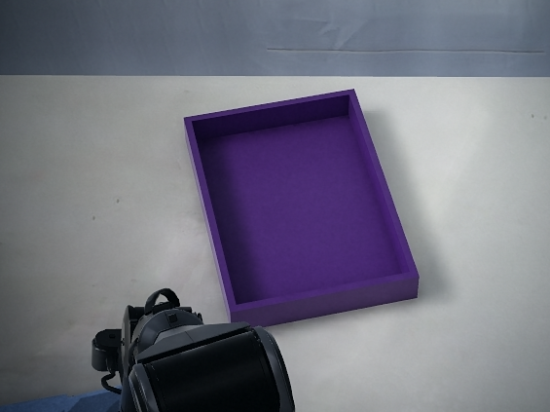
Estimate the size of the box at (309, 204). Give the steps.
True span ≈ 20.5 cm
Opposite edges: (206, 229), (388, 186)
Span in the image = √((388 − 206)² + (229 − 186)²) = 187 px
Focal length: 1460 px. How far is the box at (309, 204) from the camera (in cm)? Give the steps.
Distance from the camera = focal length × true span ÷ span in the image = 1460 × 20.5 ÷ 187 = 160.1 cm
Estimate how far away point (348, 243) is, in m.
1.597
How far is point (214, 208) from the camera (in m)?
1.628
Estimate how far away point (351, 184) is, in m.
1.652
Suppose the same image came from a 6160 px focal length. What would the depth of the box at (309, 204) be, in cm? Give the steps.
Distance from the camera = focal length × true span ÷ span in the image = 6160 × 20.5 ÷ 187 = 675.3 cm
